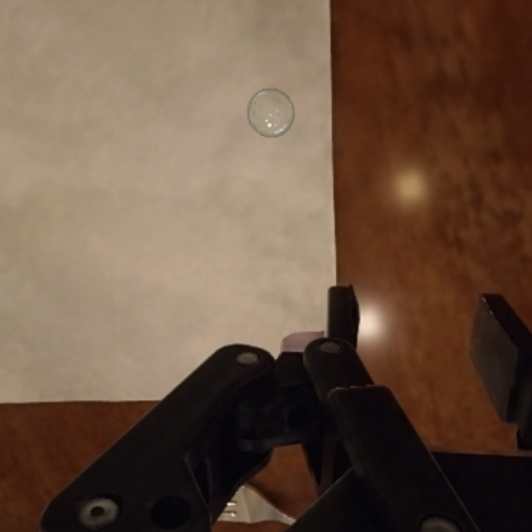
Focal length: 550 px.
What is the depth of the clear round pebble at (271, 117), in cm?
19.5
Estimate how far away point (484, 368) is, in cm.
15.8
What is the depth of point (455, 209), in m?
0.22
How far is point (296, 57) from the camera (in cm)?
20.1
